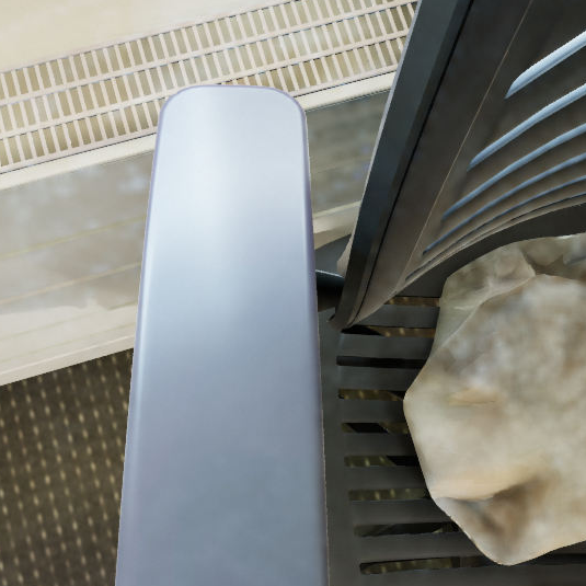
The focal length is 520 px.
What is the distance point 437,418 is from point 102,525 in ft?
2.047

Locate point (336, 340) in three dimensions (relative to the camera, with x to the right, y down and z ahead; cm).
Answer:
(3.3, 3.9, 39.8)

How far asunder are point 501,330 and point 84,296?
0.329m

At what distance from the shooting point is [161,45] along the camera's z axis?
0.944 ft

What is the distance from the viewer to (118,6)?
0.292m

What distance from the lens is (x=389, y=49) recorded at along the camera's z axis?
11.59 inches

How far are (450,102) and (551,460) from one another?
27.6 cm

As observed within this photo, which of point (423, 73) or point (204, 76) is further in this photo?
point (204, 76)

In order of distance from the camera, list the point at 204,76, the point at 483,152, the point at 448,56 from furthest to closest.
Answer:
1. the point at 204,76
2. the point at 483,152
3. the point at 448,56

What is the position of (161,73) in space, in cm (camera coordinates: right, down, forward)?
(-6.8, -11.1, 28.3)

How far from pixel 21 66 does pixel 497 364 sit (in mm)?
312

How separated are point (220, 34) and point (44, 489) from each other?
28.62 inches

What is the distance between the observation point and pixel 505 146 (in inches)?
6.49

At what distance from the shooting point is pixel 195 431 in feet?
0.412

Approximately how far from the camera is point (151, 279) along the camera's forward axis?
0.145 meters

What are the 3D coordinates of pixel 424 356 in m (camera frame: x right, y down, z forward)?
(0.105, 0.054, 0.416)

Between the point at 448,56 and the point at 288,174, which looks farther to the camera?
the point at 288,174

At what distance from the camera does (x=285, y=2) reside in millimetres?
298

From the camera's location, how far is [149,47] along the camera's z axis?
28.7 cm

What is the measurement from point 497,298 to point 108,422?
0.643 meters

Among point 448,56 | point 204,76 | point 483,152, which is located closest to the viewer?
point 448,56

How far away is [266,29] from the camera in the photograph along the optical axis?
29.3cm
